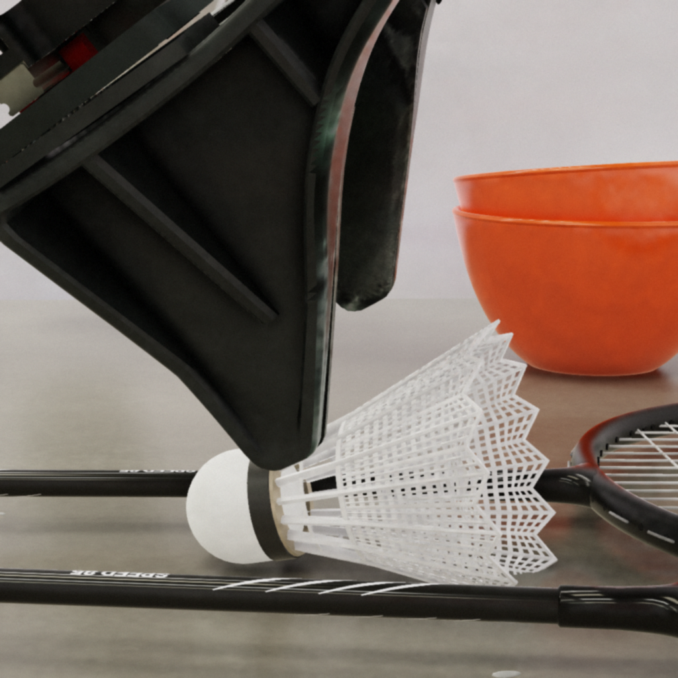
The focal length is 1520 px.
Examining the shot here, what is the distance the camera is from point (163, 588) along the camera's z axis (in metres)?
0.295

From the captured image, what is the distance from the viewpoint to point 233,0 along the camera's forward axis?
355 millimetres

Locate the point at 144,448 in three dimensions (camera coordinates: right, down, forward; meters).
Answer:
(-0.060, 0.034, 0.474)

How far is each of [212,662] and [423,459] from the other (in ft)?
0.201

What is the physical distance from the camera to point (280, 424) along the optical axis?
0.303m

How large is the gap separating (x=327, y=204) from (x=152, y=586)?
8.3 centimetres

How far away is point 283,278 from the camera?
0.287 metres

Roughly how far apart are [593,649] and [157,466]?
0.593ft

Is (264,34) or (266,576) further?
(266,576)

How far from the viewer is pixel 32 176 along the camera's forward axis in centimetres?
26.8

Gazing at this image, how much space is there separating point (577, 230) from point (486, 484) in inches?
8.19

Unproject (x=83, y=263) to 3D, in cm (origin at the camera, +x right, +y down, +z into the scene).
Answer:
(-4.8, -1.4, 28.7)

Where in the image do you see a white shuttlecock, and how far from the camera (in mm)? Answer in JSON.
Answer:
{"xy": [249, 527], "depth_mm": 346}

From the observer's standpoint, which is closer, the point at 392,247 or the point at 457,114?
the point at 392,247

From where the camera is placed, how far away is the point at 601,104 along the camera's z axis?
0.857 meters

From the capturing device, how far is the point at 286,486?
35.6 centimetres

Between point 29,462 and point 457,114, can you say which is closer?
point 29,462

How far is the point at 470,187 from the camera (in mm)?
586
